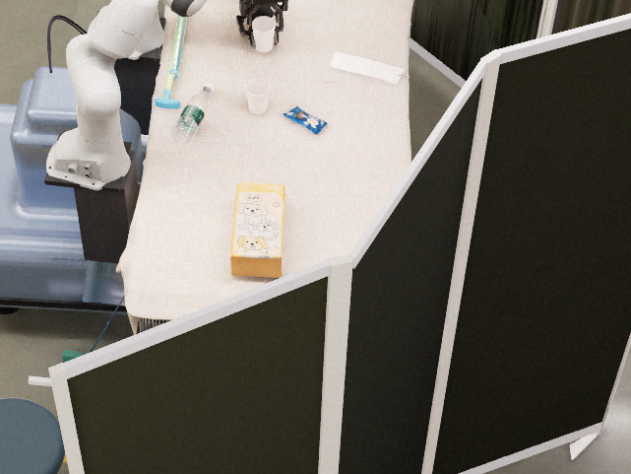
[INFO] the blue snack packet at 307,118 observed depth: 13.9 ft.
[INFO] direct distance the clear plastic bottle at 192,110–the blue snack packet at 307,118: 1.1 ft.
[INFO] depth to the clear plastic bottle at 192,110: 13.7 ft.
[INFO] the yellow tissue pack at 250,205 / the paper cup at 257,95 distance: 1.5 ft.
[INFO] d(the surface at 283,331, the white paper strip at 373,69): 5.9 ft.
